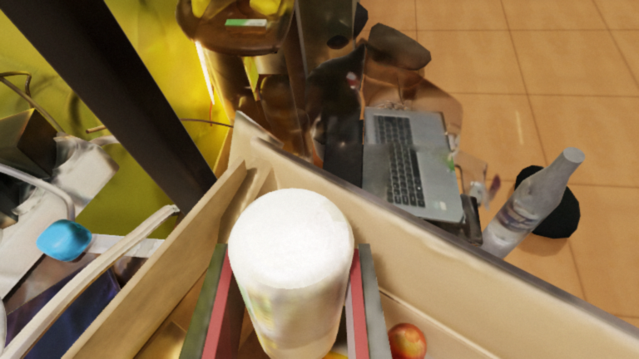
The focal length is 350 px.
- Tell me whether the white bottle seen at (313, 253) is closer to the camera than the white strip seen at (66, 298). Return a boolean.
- True
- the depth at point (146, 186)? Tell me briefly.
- Somewhere near 31.3 in.
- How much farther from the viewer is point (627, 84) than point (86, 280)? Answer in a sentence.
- The gap is 41.4 in.
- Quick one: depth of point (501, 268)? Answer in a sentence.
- Point (501, 268) sits about 3.4 in away.
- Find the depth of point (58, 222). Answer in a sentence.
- Point (58, 222) sits about 11.2 in away.
